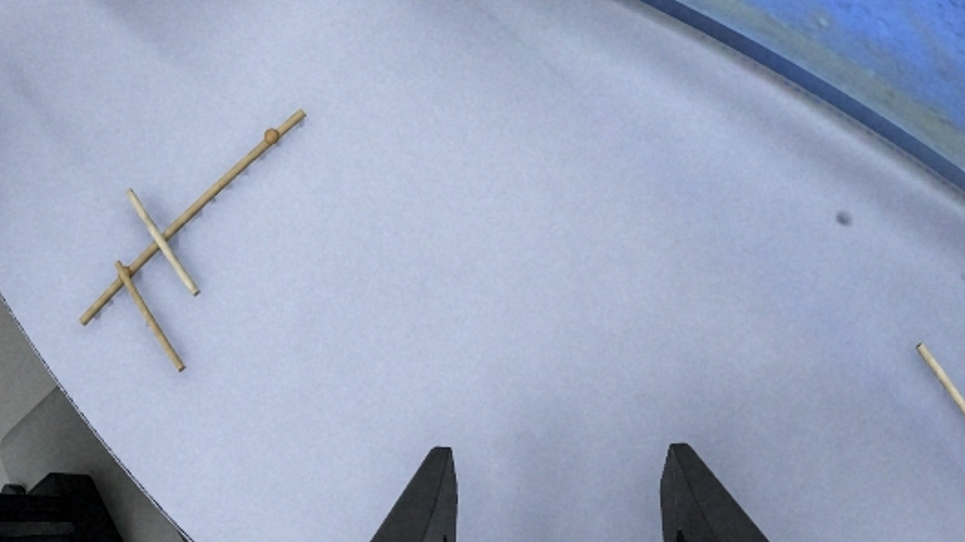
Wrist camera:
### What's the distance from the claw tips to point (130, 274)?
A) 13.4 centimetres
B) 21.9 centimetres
A

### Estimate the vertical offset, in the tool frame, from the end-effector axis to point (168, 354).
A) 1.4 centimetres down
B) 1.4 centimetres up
A

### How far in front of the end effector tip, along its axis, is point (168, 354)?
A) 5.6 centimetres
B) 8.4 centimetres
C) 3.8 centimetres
C

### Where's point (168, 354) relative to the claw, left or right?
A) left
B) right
A

